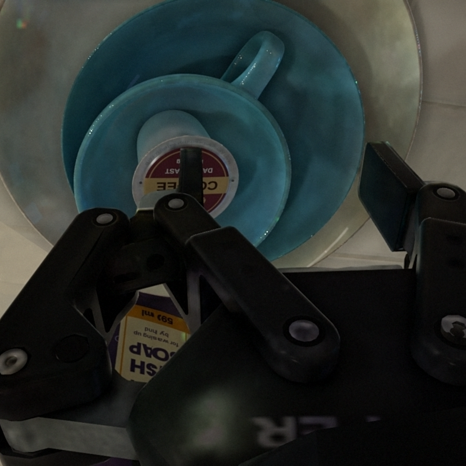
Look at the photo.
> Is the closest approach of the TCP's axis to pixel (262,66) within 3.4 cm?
yes
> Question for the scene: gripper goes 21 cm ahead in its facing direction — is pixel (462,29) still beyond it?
no
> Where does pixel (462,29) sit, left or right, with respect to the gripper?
Pixel (462,29)? right.
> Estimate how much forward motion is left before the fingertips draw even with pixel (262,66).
Still 5.0 cm.
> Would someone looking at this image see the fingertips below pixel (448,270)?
No.
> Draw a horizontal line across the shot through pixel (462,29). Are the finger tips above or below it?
The finger tips appear below pixel (462,29) in the shot.
